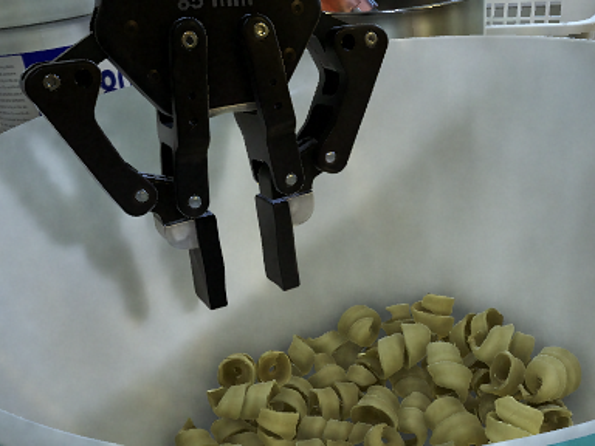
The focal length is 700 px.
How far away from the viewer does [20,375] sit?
237mm

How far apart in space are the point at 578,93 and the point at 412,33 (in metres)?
0.174

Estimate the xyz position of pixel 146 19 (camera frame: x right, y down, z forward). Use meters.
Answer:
(-0.050, -0.068, 0.234)

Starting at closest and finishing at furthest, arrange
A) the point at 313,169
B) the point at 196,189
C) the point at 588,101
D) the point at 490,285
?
the point at 196,189 < the point at 313,169 < the point at 588,101 < the point at 490,285

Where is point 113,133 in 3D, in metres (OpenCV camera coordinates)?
(-0.086, -0.042, 0.329)

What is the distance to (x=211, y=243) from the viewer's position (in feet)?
0.858

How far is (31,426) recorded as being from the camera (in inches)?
4.65

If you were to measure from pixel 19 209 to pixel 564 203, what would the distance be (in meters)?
0.233

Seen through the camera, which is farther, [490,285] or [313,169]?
[490,285]

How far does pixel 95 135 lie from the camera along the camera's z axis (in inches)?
9.17

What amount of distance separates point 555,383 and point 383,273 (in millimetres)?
117

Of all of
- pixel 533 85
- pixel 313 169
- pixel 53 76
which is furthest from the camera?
pixel 533 85

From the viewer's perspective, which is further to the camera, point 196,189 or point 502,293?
point 502,293

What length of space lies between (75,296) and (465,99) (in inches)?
8.07

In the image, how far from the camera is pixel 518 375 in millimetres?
291

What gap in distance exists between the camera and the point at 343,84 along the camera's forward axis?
26.9cm

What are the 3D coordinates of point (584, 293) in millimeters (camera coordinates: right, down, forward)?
(124, 30, 298)

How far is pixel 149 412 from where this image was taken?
0.999 ft

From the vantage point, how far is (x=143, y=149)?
0.339 meters

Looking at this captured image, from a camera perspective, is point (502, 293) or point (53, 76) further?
point (502, 293)

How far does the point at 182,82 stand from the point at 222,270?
0.237 ft

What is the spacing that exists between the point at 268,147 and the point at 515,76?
5.40 inches

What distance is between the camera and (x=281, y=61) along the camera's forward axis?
24.9 centimetres
